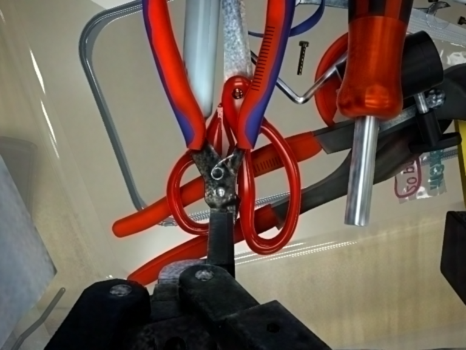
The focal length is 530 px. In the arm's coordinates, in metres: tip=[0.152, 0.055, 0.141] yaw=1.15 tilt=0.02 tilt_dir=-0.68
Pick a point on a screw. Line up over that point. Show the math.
Screw: at (302, 44)
Going straight down, the gripper lands at: (289, 129)
Gap right in the image ≈ 0.005 m
Gap up in the image ≈ 0.047 m
Image right, in the arm's axes = (cos(yaw), sin(yaw)) = (cos(1.15), sin(1.15)) = (0.408, 0.913)
Image up, in the arm's axes = (-sin(yaw), cos(yaw)) = (-0.913, 0.408)
Move = gap right × image right + gap up × image up = 0.005 × (0.408, 0.913) + 0.047 × (-0.913, 0.408) = (-0.041, 0.024) m
Goal = tip + move = (0.152, 0.055) + (-0.041, 0.024) = (0.111, 0.079) m
Length of the move = √((-0.041)² + 0.024²) = 0.048 m
Lined up to begin with (within 0.02 m)? 0.048 ≥ 0.02, so no
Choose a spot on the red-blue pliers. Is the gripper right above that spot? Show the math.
Red-blue pliers: at (222, 185)
Going straight down, the gripper lands at: (289, 129)
Gap right in the image ≈ -0.038 m
Gap up in the image ≈ -0.019 m
Image right, in the arm's axes = (cos(yaw), sin(yaw)) = (cos(1.15), sin(1.15)) = (0.408, 0.913)
Image up, in the arm's axes = (-sin(yaw), cos(yaw)) = (-0.913, 0.408)
Move = gap right × image right + gap up × image up = -0.038 × (0.408, 0.913) + (-0.019) × (-0.913, 0.408) = (0.002, -0.042) m
Goal = tip + move = (0.152, 0.055) + (0.002, -0.042) = (0.154, 0.013) m
Length of the move = √(0.002² + (-0.042)²) = 0.042 m
Lined up (within 0.02 m)? 0.042 ≥ 0.02, so no
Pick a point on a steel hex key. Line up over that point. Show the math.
Steel hex key: at (317, 84)
Going straight down, the gripper lands at: (289, 129)
Gap right in the image ≈ 0.013 m
Gap up in the image ≈ 0.027 m
Image right, in the arm's axes = (cos(yaw), sin(yaw)) = (cos(1.15), sin(1.15)) = (0.408, 0.913)
Image up, in the arm's axes = (-sin(yaw), cos(yaw)) = (-0.913, 0.408)
Move = gap right × image right + gap up × image up = 0.013 × (0.408, 0.913) + 0.027 × (-0.913, 0.408) = (-0.019, 0.023) m
Goal = tip + move = (0.152, 0.055) + (-0.019, 0.023) = (0.133, 0.078) m
Length of the move = √((-0.019)² + 0.023²) = 0.030 m
Lined up to begin with (within 0.02 m)? 0.030 ≥ 0.02, so no
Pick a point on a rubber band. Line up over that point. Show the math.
Rubber band: at (313, 22)
Going straight down, the gripper lands at: (289, 129)
Gap right in the image ≈ 0.010 m
Gap up in the image ≈ 0.058 m
Image right, in the arm's axes = (cos(yaw), sin(yaw)) = (cos(1.15), sin(1.15)) = (0.408, 0.913)
Image up, in the arm's axes = (-sin(yaw), cos(yaw)) = (-0.913, 0.408)
Move = gap right × image right + gap up × image up = 0.010 × (0.408, 0.913) + 0.058 × (-0.913, 0.408) = (-0.049, 0.033) m
Goal = tip + move = (0.152, 0.055) + (-0.049, 0.033) = (0.103, 0.088) m
Length of the move = √((-0.049)² + 0.033²) = 0.059 m
Lined up to begin with (within 0.02 m)? 0.059 ≥ 0.02, so no
